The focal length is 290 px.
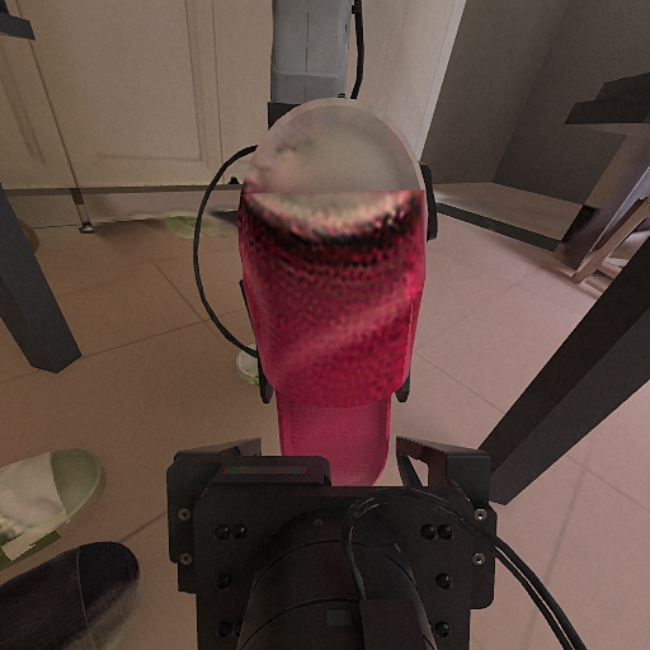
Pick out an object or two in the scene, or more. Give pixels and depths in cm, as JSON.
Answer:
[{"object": "pink slipper", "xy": [320, 334], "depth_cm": 12.5}]

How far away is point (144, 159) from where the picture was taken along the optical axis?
79.3 cm

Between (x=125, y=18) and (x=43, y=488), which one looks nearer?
(x=43, y=488)

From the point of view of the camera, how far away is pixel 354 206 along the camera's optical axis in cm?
11.6

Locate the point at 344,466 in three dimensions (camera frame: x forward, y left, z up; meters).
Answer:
(0.216, -0.015, -0.106)

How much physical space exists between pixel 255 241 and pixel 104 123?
0.895 meters

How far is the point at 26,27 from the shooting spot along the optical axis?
239 millimetres

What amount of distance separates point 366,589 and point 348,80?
4.617 ft

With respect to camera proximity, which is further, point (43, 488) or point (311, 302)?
point (43, 488)

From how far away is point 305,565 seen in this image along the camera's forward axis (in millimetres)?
83

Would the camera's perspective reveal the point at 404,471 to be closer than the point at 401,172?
No

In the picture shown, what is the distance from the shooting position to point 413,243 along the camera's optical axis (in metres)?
0.129

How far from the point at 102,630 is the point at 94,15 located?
40.27 inches

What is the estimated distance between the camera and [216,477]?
113mm

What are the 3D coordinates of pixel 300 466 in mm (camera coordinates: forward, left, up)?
(121, 10, -59)

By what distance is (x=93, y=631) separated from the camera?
221mm

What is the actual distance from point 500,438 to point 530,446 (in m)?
0.037

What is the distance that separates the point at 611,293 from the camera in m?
0.230
